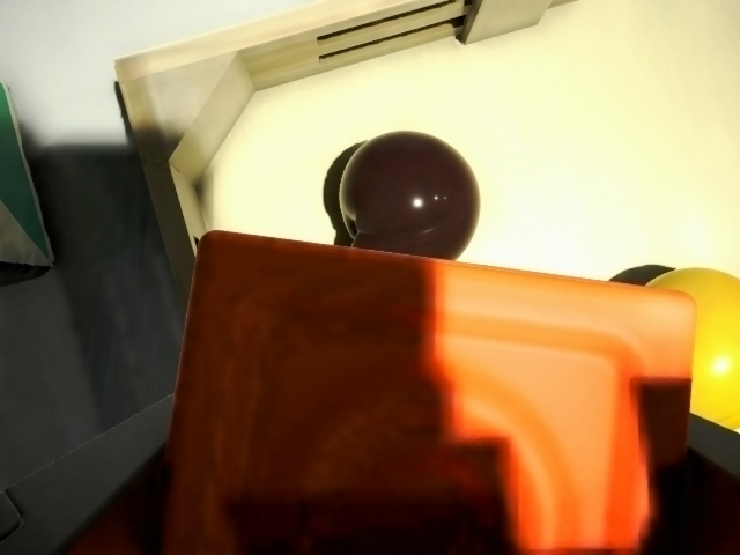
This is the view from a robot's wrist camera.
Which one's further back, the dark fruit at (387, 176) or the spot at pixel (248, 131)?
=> the spot at pixel (248, 131)
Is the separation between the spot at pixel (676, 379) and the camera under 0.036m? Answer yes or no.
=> no
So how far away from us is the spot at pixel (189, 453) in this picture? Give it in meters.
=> 0.082m
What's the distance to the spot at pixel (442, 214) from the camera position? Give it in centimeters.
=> 27.3cm
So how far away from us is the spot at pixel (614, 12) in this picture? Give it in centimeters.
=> 32.9cm
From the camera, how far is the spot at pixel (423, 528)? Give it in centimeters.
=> 8.3cm
